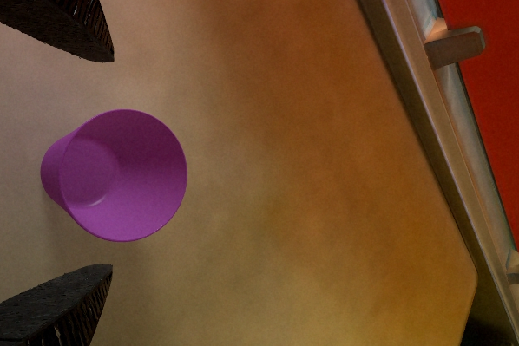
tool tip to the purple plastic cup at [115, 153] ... 0.11m
